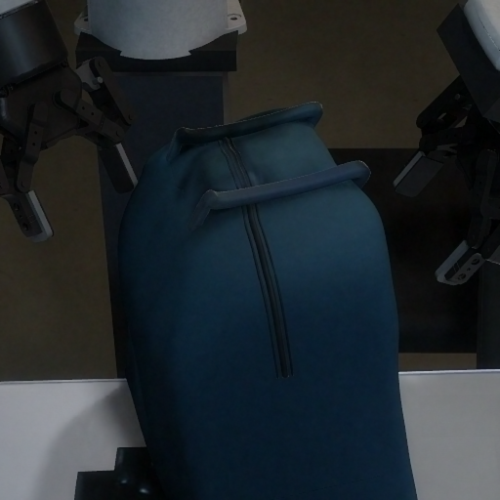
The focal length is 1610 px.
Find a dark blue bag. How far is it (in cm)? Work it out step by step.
Position in the image: (283, 270)
Endpoints: (128, 326), (395, 297)
Span in pixels = √((395 − 128)² + (326 − 297)²) = 269 px
Real span ≈ 17.9 cm
Depth = focal length × real span / span in pixels = 1610 × 17.9 / 269 = 107.1 cm
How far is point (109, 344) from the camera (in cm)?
254.1
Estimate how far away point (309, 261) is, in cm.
100.8
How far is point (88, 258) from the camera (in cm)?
274.1
